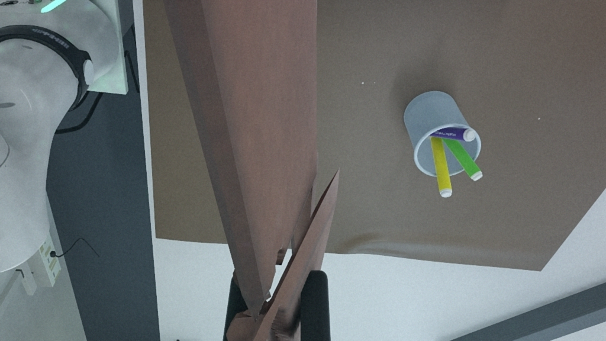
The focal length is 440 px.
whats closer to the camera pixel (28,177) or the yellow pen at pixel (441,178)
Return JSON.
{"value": "pixel (28,177)"}
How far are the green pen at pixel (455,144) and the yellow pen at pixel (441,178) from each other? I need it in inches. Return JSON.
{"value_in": 2.1}
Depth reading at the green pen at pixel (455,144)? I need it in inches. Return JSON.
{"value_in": 24.5}
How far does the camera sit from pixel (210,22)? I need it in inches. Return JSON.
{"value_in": 1.8}
